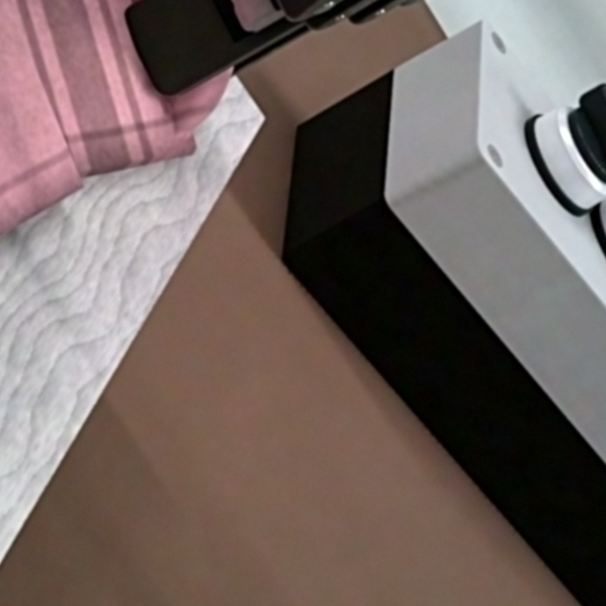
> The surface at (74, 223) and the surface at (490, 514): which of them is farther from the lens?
The surface at (490, 514)
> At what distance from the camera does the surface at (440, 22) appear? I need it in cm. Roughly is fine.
Approx. 122 cm
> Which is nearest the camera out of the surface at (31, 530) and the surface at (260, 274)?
The surface at (31, 530)
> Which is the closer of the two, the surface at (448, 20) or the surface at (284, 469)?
The surface at (284, 469)
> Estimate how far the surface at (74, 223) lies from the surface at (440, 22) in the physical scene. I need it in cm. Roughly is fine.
Approx. 50 cm
